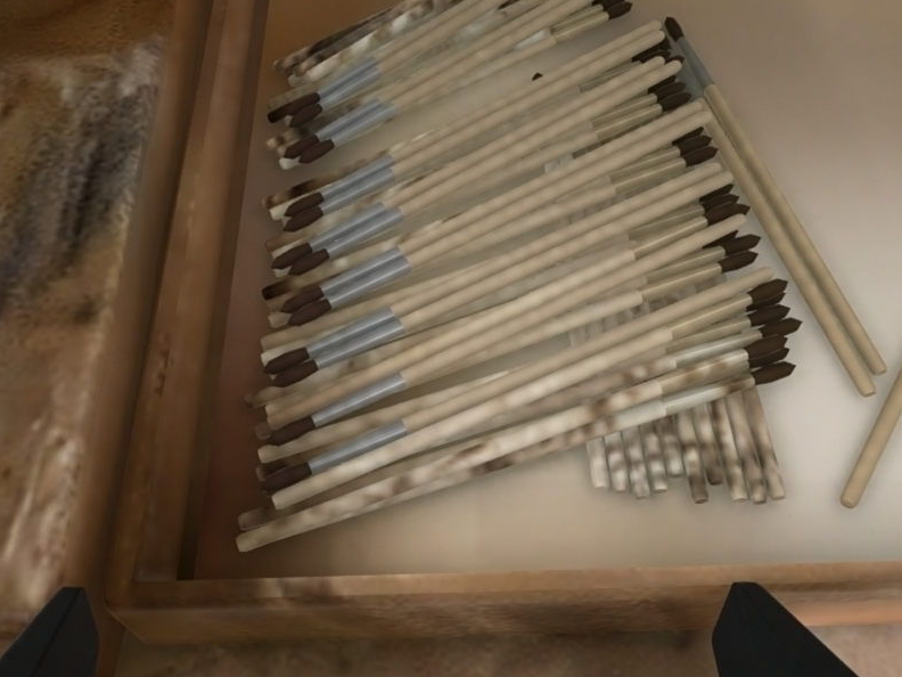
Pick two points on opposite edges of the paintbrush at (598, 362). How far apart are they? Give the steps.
Actual span ~ 20.2 cm
Endpoints: (273, 503), (787, 281)
Span in the image = sqrt((787 - 273)**2 + (503 - 281)**2) = 560 px
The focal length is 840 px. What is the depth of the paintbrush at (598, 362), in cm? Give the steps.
Distance = focal length * actual span / span in the image = 840 * 20.2 / 560 = 30.3 cm
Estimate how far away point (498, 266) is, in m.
0.32
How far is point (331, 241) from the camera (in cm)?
33.7
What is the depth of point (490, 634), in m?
0.26
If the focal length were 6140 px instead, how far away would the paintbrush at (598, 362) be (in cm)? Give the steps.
Distance = focal length * actual span / span in the image = 6140 * 20.2 / 560 = 221.5 cm
